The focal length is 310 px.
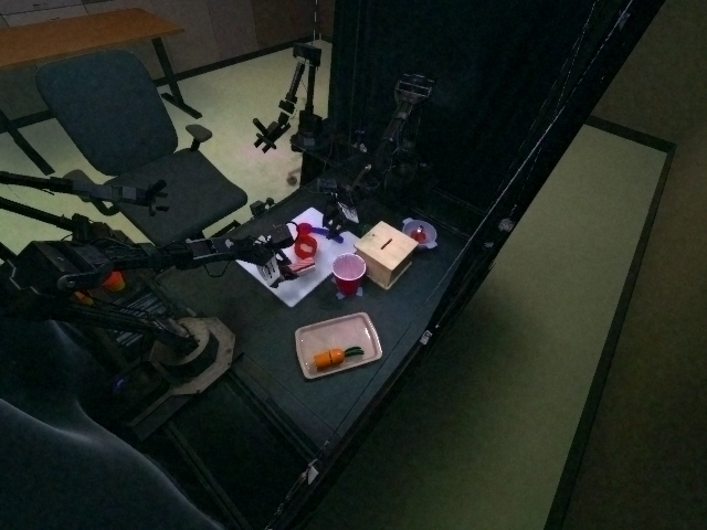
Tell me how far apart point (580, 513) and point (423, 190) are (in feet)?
4.400

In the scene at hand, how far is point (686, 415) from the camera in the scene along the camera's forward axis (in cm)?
97.6

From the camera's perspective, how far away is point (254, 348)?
2.756ft

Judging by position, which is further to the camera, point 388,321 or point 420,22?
point 420,22

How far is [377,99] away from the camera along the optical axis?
124.1 centimetres

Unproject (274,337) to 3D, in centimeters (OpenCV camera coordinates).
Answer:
(-22.3, 20.4, 86.3)

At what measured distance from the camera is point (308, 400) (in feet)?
2.511

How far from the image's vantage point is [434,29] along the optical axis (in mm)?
971

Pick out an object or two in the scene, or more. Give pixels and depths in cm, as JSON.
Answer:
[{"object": "red cup", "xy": [343, 264], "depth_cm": 94.9}, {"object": "pale pink tray", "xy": [323, 336], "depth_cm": 87.0}, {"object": "wooden box", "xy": [379, 256], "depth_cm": 92.5}]

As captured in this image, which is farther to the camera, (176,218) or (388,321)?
(176,218)

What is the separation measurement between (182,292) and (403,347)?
68.6 centimetres

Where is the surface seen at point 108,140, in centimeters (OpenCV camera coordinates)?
(-115.7, -58.7, 144.3)

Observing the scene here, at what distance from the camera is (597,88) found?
80.0 cm

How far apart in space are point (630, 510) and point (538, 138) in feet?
4.052

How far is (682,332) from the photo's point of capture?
4.072 ft

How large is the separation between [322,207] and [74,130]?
1164 mm

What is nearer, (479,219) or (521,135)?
(521,135)

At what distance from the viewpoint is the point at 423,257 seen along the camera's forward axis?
42.42 inches
